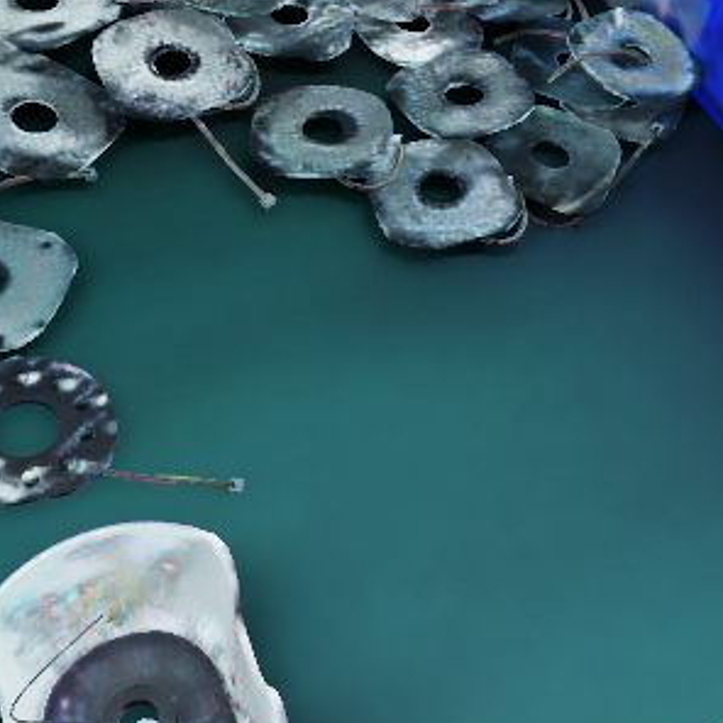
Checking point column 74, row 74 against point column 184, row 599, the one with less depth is point column 184, row 599.
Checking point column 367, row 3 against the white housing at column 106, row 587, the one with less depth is the white housing at column 106, row 587.
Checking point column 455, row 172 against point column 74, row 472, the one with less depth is point column 74, row 472.
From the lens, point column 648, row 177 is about 0.493 metres away.
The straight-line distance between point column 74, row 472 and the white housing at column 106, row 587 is 0.049 metres.
